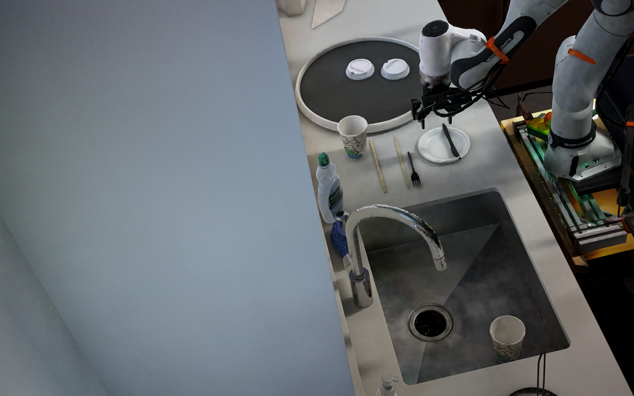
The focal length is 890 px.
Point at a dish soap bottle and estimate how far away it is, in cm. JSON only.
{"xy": [327, 198], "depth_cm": 239.7}
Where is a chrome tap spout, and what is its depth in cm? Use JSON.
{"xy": [351, 233], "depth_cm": 207.4}
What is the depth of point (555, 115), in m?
2.468
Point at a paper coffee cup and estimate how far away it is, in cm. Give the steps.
Location: (354, 140)
Edge pixels: (352, 115), (352, 160)
Size in the image = 160 - 115 = 45 px
Physical size ≈ 13.4 cm
Distance = focal length * physical size / size in the image = 890 * 13.4 / 45 = 265.0 cm
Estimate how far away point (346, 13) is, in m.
3.146
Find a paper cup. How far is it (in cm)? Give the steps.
Location: (505, 349)
Edge pixels: (493, 342), (525, 334)
Size in the image = sqrt((525 - 493)^2 + (342 - 334)^2) = 33 px
Physical size ≈ 8.3 cm
Distance = focal length * physical size / size in the image = 890 * 8.3 / 33 = 223.8 cm
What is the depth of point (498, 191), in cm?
249.0
